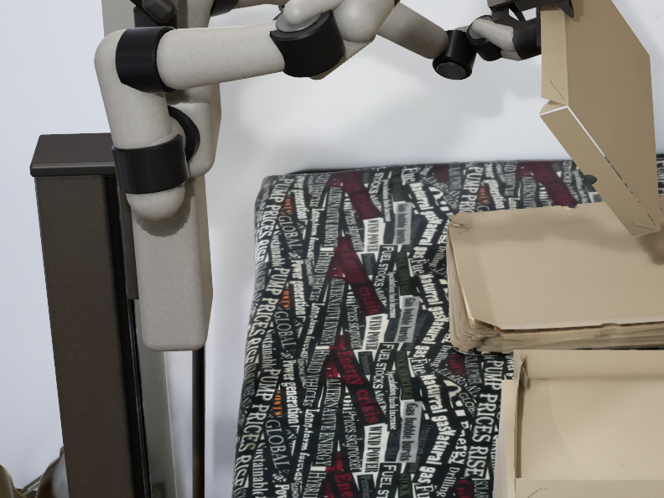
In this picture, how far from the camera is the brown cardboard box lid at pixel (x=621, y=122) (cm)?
352 centimeters.
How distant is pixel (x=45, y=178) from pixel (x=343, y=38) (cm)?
52 centimeters.
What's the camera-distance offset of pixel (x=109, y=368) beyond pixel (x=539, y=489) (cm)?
49 centimeters.
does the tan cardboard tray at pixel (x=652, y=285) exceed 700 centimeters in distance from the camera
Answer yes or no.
No.
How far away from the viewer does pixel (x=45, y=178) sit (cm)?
338 centimeters.
